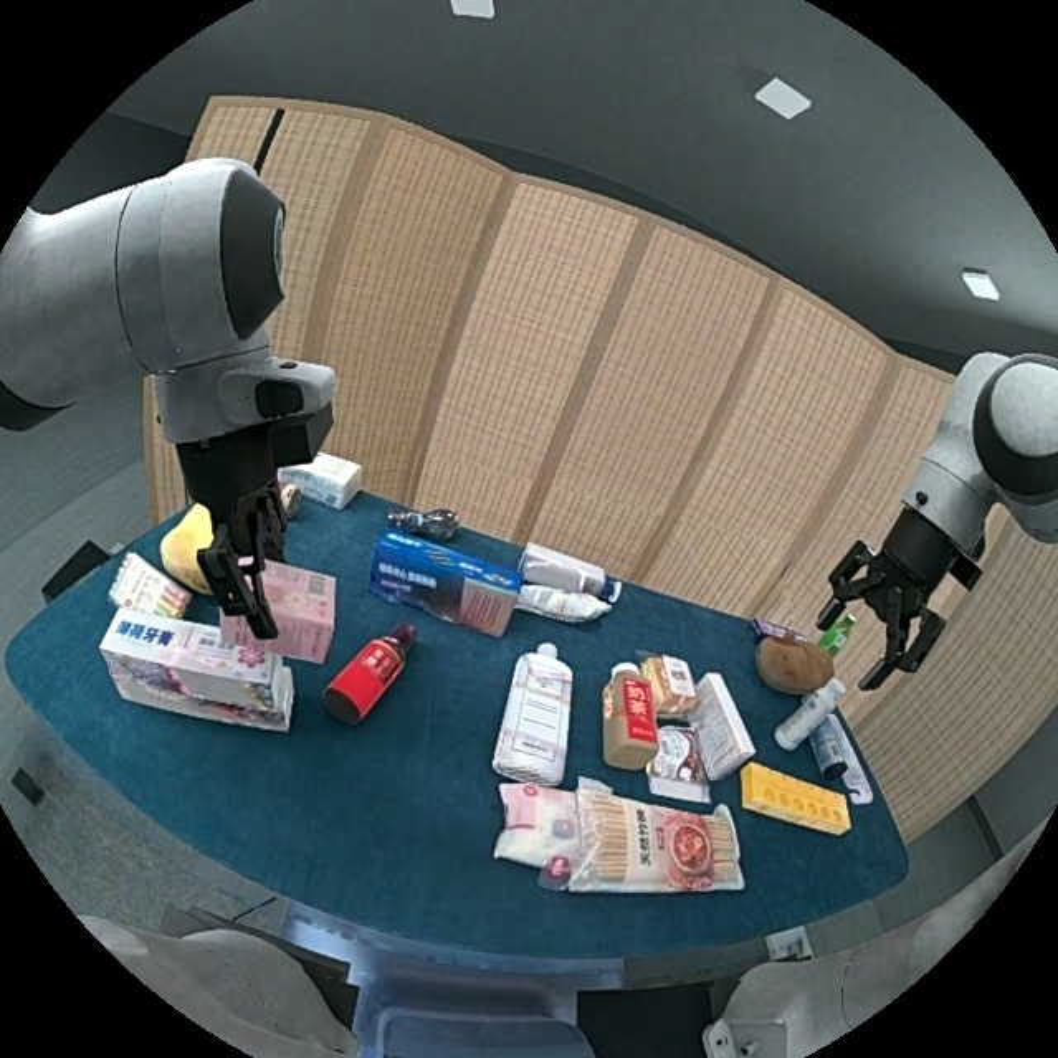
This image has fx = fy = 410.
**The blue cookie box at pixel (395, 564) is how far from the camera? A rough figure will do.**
55 cm

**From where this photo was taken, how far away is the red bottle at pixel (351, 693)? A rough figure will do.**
37 cm

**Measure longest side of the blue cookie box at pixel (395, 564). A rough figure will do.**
21 cm

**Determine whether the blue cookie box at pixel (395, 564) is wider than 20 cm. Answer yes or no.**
No

